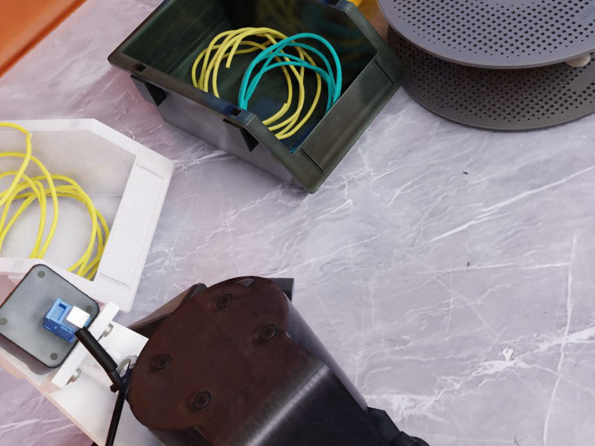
From the camera, how far is the teal cable seen at x=335, y=96? In centimetres, please. Just the number.

54

Say the depth of the yellow cable seen at x=273, y=34. In centimetres, please. Just the number.

58

Checking: how far is the yellow cables seen at x=47, y=191 from my camera right now? In centimetres, please. Just the number.

58

